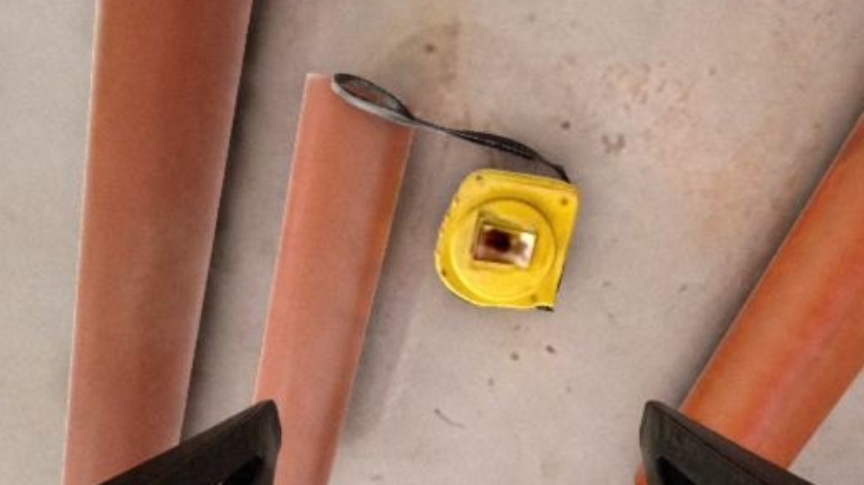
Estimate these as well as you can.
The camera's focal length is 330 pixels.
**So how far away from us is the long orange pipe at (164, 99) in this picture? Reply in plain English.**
15.7 centimetres from the camera.

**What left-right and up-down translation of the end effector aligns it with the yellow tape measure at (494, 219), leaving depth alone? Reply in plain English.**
Adjust 1.9 centimetres right and 3.0 centimetres up.

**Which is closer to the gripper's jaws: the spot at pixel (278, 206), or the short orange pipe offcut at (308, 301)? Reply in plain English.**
That's the short orange pipe offcut at (308, 301).

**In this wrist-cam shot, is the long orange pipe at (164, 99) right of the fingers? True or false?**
False.

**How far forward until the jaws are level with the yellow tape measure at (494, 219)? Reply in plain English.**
10.6 centimetres along the approach axis.

